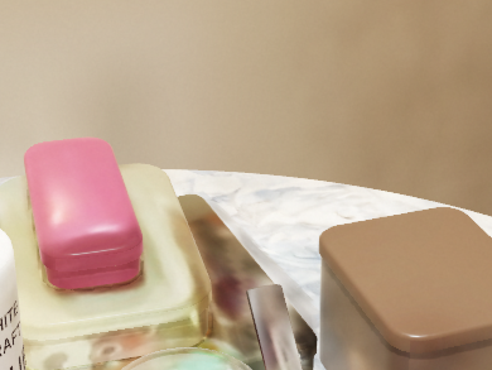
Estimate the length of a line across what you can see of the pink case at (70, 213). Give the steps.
True span ≈ 6.8 cm
Endpoints: (34, 220), (131, 203)
Apparent span = sqrt((131 - 34)^2 + (220 - 203)^2) = 98 px
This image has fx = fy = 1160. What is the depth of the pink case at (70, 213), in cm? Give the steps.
Distance from the camera = focal length * true span / apparent span = 1160 * 6.8 / 98 = 80.5 cm
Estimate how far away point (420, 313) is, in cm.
75.4
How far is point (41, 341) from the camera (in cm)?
74.8
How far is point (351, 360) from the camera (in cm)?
81.9
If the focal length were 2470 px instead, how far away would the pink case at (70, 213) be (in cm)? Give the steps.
Distance from the camera = focal length * true span / apparent span = 2470 * 6.8 / 98 = 171.4 cm
